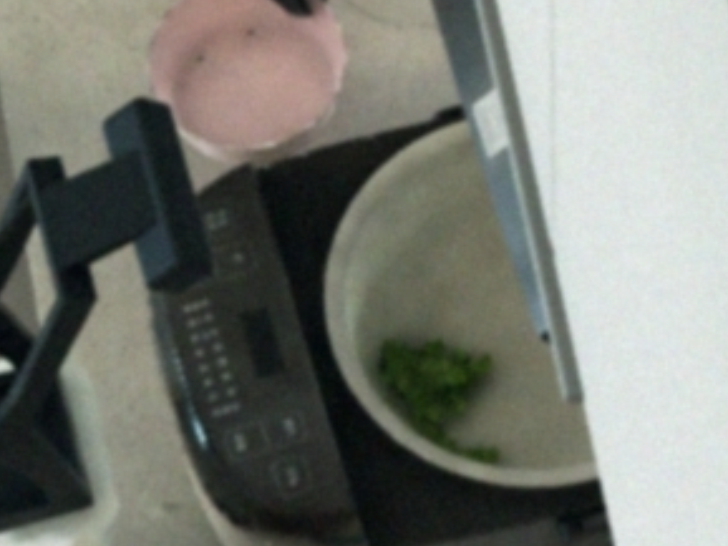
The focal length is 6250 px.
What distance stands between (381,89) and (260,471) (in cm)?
39.7

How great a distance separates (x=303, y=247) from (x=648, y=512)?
36.10 inches

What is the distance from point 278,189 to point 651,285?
43.83 inches

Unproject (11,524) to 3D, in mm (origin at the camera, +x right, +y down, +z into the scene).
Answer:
(-192, 137, 3395)

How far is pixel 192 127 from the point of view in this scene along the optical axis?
371.7 cm

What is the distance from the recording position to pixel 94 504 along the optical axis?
340.0 centimetres

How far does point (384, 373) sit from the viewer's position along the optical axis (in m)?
3.611

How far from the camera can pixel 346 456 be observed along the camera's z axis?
3.493 m

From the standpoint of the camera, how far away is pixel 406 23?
3.797 metres

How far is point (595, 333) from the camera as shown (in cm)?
275.3

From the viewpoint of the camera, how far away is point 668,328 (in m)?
2.428

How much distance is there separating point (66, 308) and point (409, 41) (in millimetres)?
658

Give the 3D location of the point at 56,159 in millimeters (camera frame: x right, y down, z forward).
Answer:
(-158, -58, 3215)

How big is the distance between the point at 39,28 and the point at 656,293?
4.576ft

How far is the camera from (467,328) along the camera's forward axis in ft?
11.940

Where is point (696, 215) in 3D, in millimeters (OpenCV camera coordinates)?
(120, -21, 2255)

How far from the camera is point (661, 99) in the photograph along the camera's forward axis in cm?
230.4
